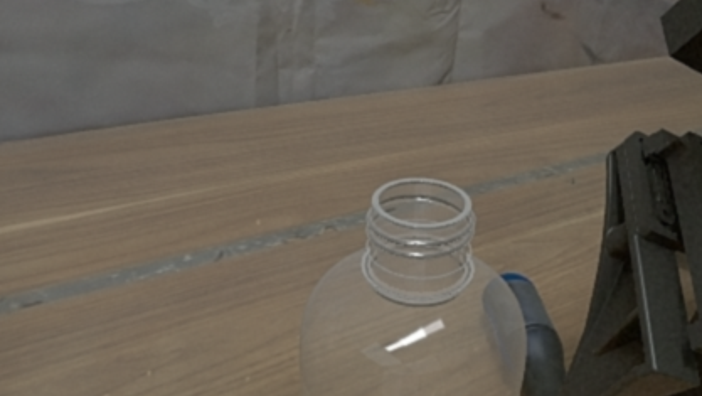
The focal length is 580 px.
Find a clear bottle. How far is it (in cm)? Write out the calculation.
Location: (431, 312)
Endpoints: (301, 386), (521, 386)
Apparent size = 521 - 301 = 220 px
Physical size ≈ 5.6 cm
Depth = focal length · physical size / apparent size = 580 · 5.6 / 220 = 14.8 cm
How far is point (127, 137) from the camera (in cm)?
57.6
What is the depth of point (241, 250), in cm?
41.4
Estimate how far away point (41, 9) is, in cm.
51.2
